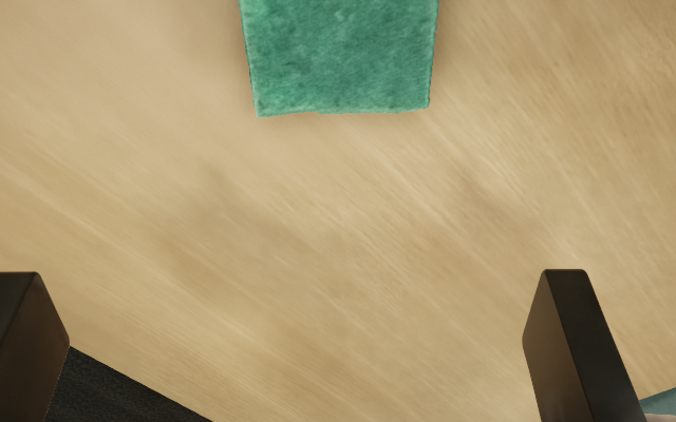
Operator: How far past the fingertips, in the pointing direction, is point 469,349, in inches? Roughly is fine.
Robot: 5 inches more.
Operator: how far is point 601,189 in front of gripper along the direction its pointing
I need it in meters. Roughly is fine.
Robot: 0.11 meters from the fingertips.
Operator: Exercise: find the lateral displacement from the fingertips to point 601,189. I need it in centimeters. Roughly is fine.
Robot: 12 centimeters to the right.
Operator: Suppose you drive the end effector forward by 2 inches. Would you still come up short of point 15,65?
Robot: Yes
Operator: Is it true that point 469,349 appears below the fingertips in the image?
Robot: Yes.
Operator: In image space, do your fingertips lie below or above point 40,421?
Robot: The fingertips appear above point 40,421 in the image.
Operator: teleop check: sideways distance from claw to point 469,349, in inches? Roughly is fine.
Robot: Approximately 3 inches to the right.
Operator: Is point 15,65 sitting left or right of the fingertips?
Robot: Looks like left.
